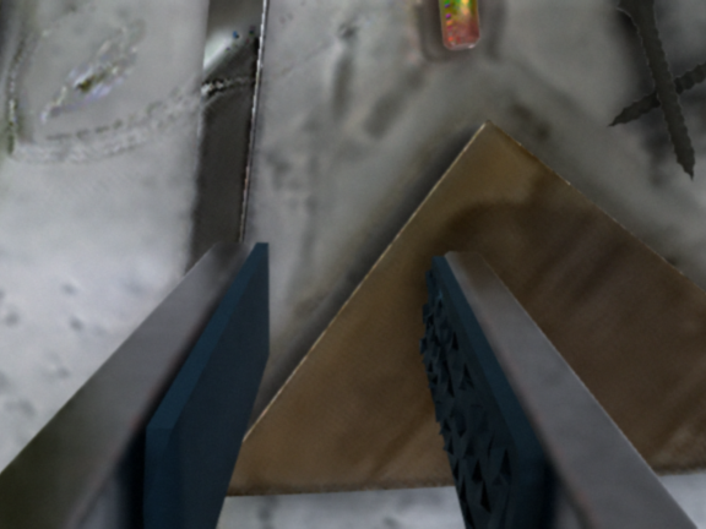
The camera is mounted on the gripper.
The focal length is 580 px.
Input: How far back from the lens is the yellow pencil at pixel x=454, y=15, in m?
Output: 0.115 meters
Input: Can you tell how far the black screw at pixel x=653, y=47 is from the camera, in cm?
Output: 11.3 centimeters
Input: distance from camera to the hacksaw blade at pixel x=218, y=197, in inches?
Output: 5.1 inches
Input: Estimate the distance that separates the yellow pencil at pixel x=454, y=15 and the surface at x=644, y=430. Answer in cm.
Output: 8.9 centimeters
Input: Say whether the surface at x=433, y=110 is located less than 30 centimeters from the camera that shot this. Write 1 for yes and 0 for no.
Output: 1
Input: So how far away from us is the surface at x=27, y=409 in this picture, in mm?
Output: 144 millimeters
